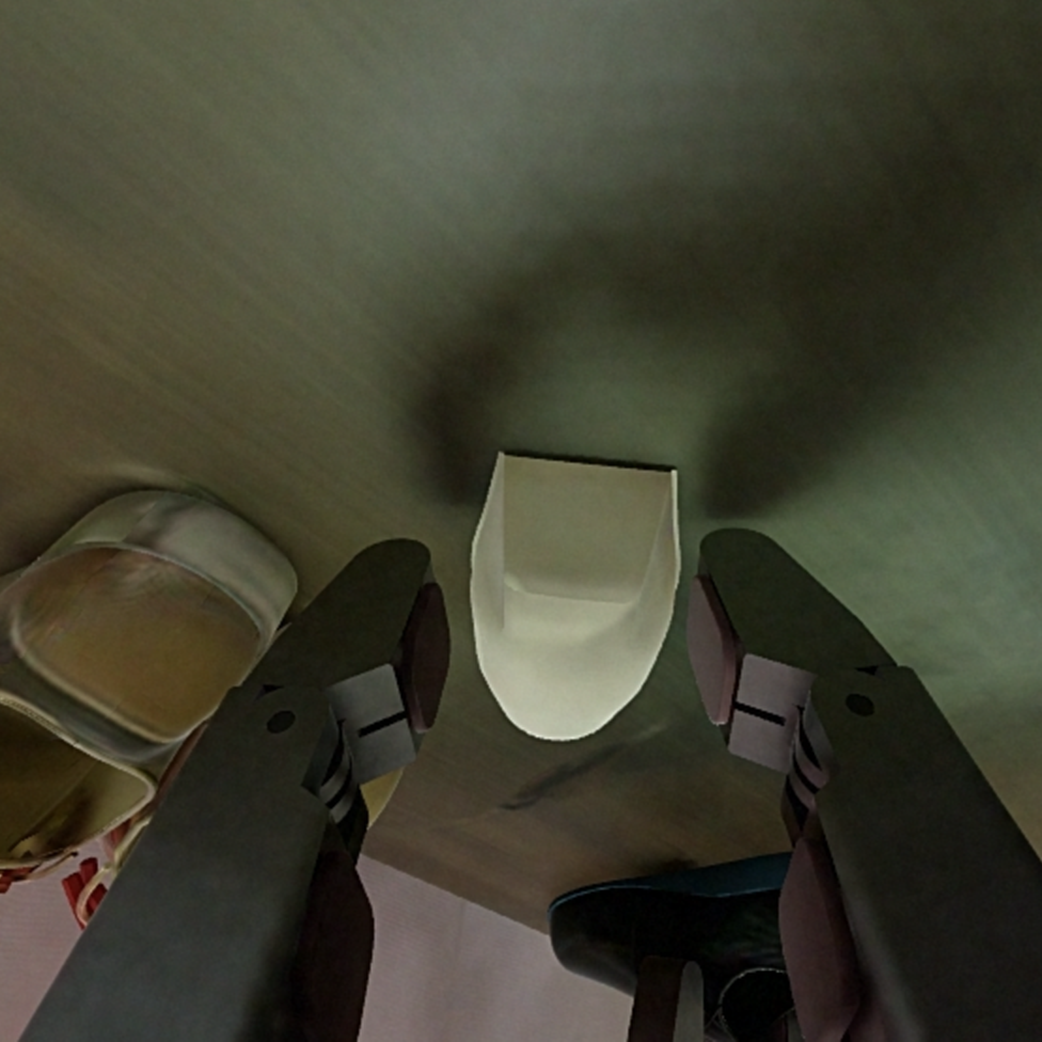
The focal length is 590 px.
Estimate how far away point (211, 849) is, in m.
0.09
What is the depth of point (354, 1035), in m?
0.09
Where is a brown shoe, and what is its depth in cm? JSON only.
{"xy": [100, 715], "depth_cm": 18.1}
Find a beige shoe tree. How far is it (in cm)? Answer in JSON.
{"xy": [542, 631], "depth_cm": 17.0}
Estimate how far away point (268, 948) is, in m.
0.08
